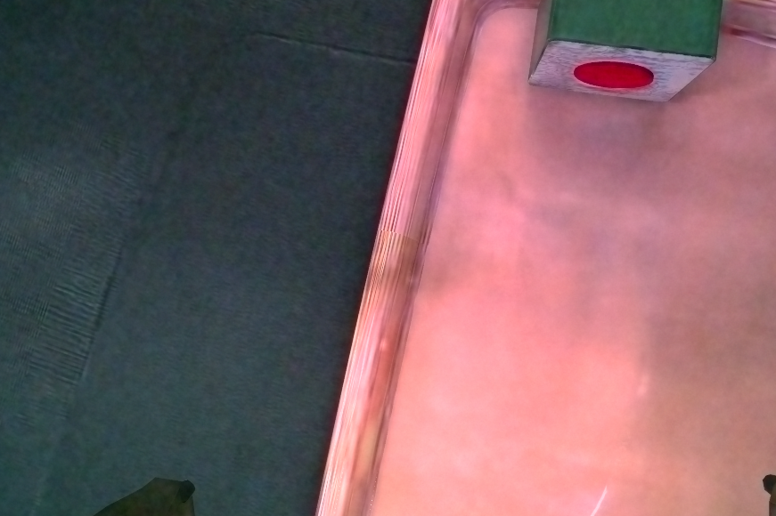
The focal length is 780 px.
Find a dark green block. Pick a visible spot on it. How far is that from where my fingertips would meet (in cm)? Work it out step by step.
Where the fingertips would meet: at (468, 507), depth ≈ 8.8 cm
Dark green block: at (624, 20), depth ≈ 17.2 cm
Forward = object depth − fingertip depth = 17.2 − 8.8 = 8.4 cm
Right of the fingertips ≈ 4.0 cm
Down from the fingertips ≈ -8.0 cm
Distance = √(forward² + right² + down²) = √(8.4² + 4.0² + (-8.0)²) = 12.3 cm
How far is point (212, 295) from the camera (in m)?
0.212
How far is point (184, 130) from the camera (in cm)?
21.3
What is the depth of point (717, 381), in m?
0.207
